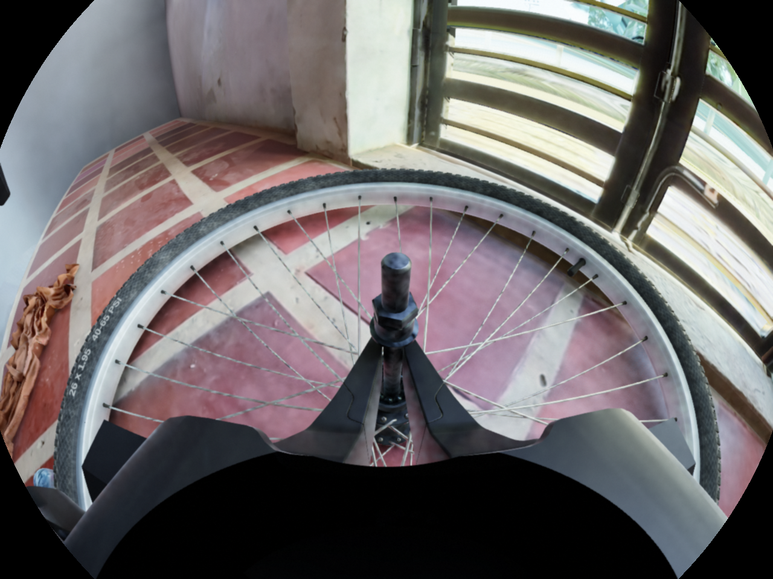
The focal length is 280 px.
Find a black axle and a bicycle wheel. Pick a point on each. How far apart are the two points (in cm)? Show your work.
Black axle: pixel (397, 306), depth ≈ 9.1 cm
Bicycle wheel: pixel (153, 283), depth ≈ 23.4 cm
Difference across the image ≈ 25.5 cm
Depth difference = 23.4 - 9.1 = 14.3 cm
Distance = √(difference across the image² + depth difference²) = √(25.5² + 14.3²) = 29.2 cm
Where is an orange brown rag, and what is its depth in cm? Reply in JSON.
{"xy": [67, 296], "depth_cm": 26.4}
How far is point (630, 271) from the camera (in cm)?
23.4
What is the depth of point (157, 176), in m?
0.589
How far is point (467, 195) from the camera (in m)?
0.335
